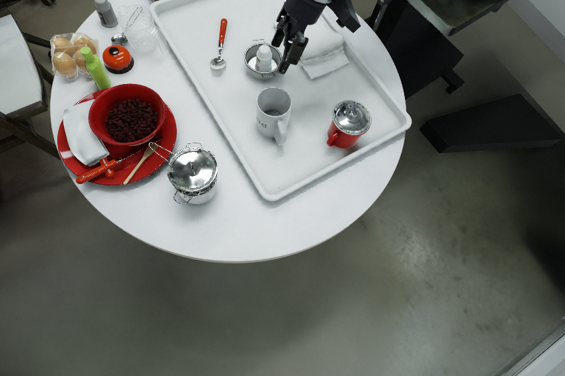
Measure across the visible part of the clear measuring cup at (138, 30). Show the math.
Real span ≈ 7.7 cm
Edges: (126, 37), (153, 23)
Span in pixels = √((153 − 126)² + (37 − 23)²) = 30 px
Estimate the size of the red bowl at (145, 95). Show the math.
Real span ≈ 16.3 cm
Edges: (88, 114), (165, 114)
Span in pixels = 165 − 88 = 77 px
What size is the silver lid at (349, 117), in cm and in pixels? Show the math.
Real span ≈ 9.4 cm
Edges: (332, 117), (371, 117)
Span in pixels = 371 − 332 = 39 px
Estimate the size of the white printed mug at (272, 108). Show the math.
Real span ≈ 11.9 cm
Edges: (268, 137), (276, 87)
Span in pixels = √((276 − 268)² + (137 − 87)²) = 51 px
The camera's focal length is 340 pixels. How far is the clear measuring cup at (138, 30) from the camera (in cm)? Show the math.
Distance from the camera = focal length × real span ÷ span in pixels = 340 × 7.7 ÷ 30 = 87.3 cm
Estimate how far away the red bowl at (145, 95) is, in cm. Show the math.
Distance from the camera = focal length × real span ÷ span in pixels = 340 × 16.3 ÷ 77 = 72.0 cm
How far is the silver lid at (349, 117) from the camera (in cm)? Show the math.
Distance from the camera = focal length × real span ÷ span in pixels = 340 × 9.4 ÷ 39 = 81.9 cm
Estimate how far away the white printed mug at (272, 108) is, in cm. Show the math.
Distance from the camera = focal length × real span ÷ span in pixels = 340 × 11.9 ÷ 51 = 79.3 cm
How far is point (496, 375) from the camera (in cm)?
141.0
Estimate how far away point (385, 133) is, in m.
0.893
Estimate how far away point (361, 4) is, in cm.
209.5
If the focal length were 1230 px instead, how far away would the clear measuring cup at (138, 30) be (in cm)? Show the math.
Distance from the camera = focal length × real span ÷ span in pixels = 1230 × 7.7 ÷ 30 = 315.7 cm
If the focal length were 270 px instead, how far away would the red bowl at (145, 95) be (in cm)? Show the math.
Distance from the camera = focal length × real span ÷ span in pixels = 270 × 16.3 ÷ 77 = 57.2 cm
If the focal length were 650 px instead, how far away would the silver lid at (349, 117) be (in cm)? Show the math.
Distance from the camera = focal length × real span ÷ span in pixels = 650 × 9.4 ÷ 39 = 156.7 cm
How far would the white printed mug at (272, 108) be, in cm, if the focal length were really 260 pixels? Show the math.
Distance from the camera = focal length × real span ÷ span in pixels = 260 × 11.9 ÷ 51 = 60.7 cm
